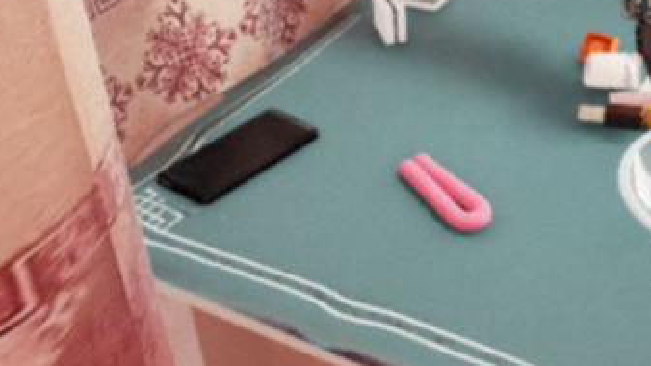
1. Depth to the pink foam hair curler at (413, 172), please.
95.6 centimeters
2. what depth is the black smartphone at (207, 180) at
99.0 centimeters
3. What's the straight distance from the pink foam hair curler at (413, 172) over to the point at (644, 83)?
28.8 centimeters
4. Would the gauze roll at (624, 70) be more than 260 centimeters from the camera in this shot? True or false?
false
